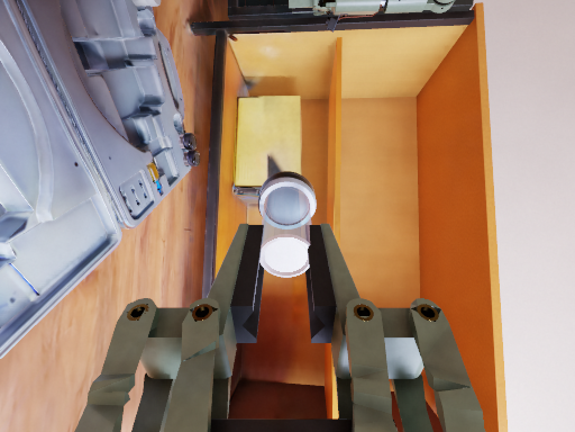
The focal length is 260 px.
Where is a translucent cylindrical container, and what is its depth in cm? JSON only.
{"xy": [285, 210], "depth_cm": 12.7}
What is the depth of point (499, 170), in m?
1.230
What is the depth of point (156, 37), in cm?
44.8
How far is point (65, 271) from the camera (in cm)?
31.2
